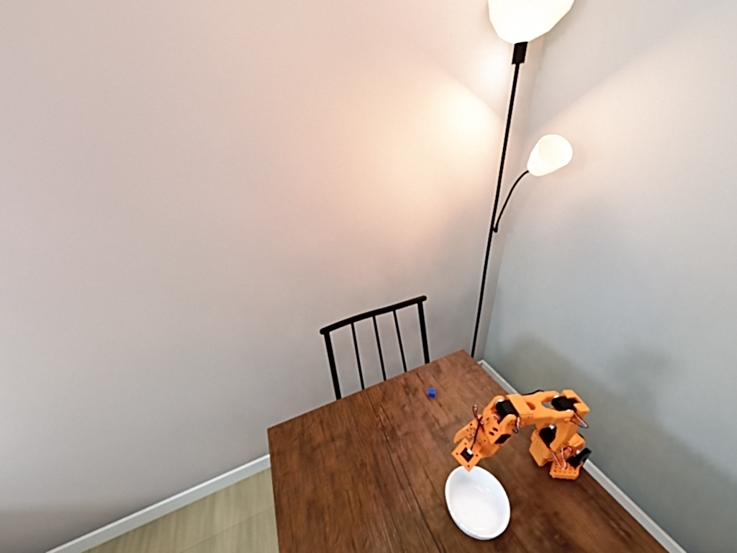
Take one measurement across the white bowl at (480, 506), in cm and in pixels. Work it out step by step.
Actual size: about 13.8 cm
Edges: (451, 515), (503, 489)
Size in pixels = sqrt((503 - 451)^2 + (515 - 489)^2) = 58 px
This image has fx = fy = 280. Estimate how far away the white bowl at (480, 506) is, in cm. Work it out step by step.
Distance = focal length * actual size / size in pixels = 280 * 13.8 / 58 = 66.6 cm
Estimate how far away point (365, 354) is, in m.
1.386
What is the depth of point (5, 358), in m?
0.802
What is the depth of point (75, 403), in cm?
93.7
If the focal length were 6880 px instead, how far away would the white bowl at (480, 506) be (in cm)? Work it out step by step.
Distance = focal length * actual size / size in pixels = 6880 * 13.8 / 58 = 1637.0 cm
